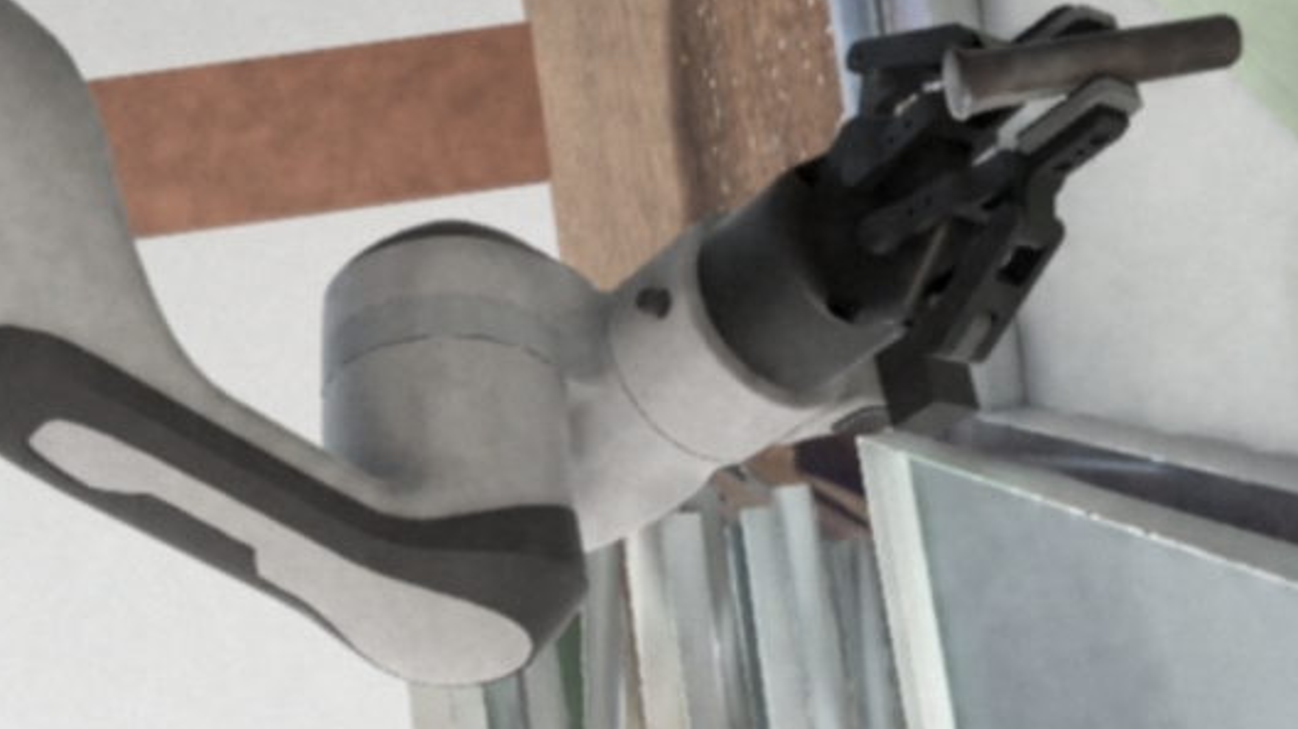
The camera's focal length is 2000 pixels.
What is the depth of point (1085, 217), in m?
0.941
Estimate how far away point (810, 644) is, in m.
1.413
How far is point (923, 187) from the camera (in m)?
0.691
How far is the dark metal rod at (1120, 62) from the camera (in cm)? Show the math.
Actual span ≈ 9.7 cm
Opposite edges: (945, 85), (1241, 47)
Apparent span = √((1241 − 945)² + (85 − 47)²) = 298 px
Depth = focal length × actual span / apparent span = 2000 × 9.7 / 298 = 65.1 cm
